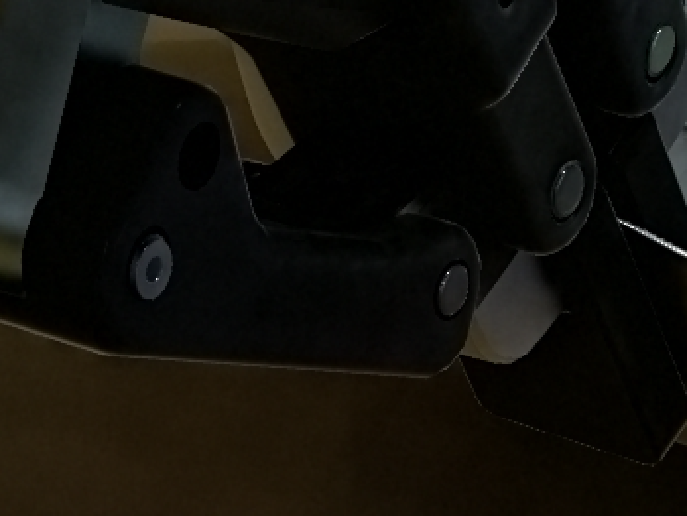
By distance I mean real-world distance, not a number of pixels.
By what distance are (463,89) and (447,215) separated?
0.018 meters

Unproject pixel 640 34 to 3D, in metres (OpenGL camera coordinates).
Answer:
(0.027, 0.020, -0.557)

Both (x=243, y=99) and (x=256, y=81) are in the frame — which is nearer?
(x=256, y=81)

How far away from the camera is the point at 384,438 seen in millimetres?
647

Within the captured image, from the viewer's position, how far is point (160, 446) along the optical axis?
0.639 metres

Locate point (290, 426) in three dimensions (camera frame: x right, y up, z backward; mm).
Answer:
(-6, -18, -646)

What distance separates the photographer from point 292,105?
55.5cm

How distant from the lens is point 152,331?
1.654 feet

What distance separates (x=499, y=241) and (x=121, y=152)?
0.065m

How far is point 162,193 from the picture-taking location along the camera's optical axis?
19.74 inches

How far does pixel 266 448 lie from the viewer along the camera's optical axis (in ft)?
2.106

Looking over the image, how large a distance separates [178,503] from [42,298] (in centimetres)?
13.2

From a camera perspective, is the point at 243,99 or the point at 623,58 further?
the point at 243,99

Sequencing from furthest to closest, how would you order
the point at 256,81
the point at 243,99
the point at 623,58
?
the point at 243,99
the point at 256,81
the point at 623,58

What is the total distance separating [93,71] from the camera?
50.4 centimetres

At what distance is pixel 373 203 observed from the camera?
1.785 ft

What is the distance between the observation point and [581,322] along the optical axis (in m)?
0.573

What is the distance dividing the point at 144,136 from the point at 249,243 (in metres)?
0.018

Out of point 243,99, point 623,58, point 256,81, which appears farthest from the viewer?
point 243,99

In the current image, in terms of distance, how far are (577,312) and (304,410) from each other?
0.082 metres

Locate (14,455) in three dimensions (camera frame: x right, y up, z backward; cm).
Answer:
(-3.4, -2.1, -63.3)

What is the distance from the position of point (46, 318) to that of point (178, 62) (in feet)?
0.667
